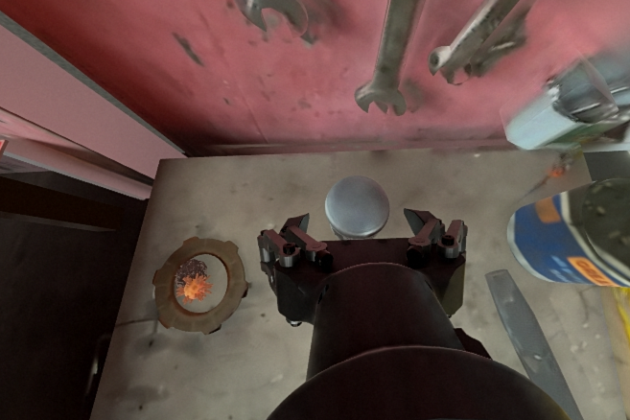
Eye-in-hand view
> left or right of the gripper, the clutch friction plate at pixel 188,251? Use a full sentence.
The lateral correction needed for the clutch friction plate is to the left.
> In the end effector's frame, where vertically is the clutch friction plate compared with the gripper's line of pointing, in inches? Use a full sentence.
Relative to where the jaws point in the wrist view, the clutch friction plate is 2 in down.
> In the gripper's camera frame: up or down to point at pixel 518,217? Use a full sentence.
In the gripper's camera frame, the direction toward pixel 518,217 is down.
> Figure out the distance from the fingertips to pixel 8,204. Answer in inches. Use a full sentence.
Measured at the fingertips, my distance to pixel 8,204 is 15 in.
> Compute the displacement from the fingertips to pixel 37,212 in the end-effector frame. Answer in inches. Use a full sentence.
The arm brings its fingertips to pixel 37,212 by translating the gripper 15 in to the left, 1 in down and 3 in forward.
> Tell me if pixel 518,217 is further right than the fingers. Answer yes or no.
Yes.
